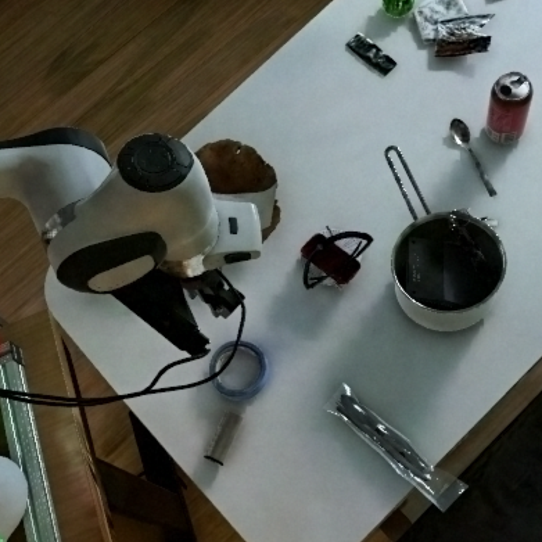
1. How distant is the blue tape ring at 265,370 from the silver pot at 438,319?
0.9 ft.
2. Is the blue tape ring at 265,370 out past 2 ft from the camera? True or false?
True.
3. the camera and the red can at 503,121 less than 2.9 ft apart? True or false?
False.
